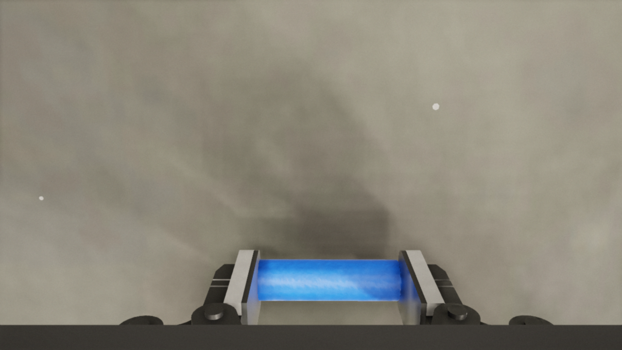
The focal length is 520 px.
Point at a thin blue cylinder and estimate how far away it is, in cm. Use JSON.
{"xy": [364, 278], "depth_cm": 17.3}
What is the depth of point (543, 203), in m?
0.19
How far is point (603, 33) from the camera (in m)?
0.17
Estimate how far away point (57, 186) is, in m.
0.19
